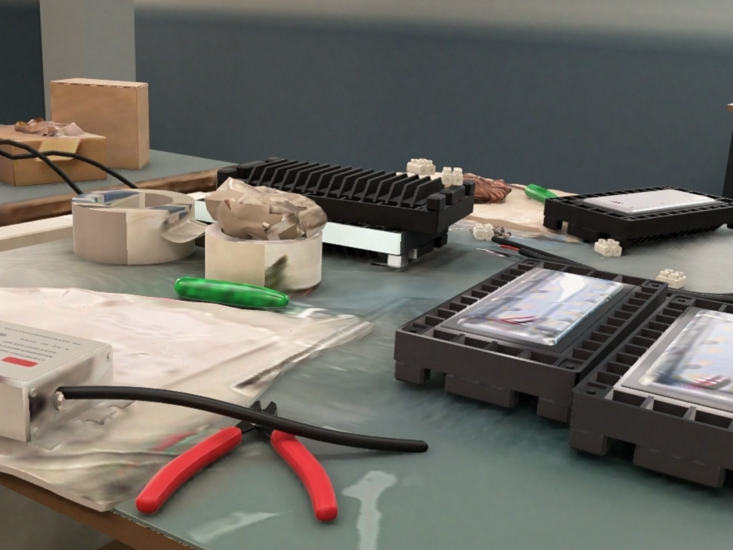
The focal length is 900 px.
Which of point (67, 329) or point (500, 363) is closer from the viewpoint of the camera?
point (500, 363)

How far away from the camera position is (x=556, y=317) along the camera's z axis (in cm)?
63.1

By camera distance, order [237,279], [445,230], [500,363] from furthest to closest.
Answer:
1. [445,230]
2. [237,279]
3. [500,363]

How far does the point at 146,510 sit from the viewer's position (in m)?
0.437

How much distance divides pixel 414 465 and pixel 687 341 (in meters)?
0.217

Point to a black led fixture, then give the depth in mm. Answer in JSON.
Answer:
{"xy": [713, 390], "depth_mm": 513}

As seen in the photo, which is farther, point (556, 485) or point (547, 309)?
point (547, 309)

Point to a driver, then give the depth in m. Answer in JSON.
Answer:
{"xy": [16, 399], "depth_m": 0.493}

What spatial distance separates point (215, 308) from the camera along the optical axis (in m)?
0.739

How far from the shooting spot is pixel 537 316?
631 millimetres

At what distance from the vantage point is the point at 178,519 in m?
0.438

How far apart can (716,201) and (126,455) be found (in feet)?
2.909

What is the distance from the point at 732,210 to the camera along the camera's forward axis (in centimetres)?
111.3

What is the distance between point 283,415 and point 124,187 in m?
0.806

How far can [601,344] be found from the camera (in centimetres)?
59.6

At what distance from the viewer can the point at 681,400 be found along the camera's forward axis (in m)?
0.509

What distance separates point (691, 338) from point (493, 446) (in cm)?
17.1

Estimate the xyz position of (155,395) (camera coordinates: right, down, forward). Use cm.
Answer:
(-11.7, 6.6, 49.7)

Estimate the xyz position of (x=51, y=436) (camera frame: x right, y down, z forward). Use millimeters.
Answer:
(-176, 91, 505)
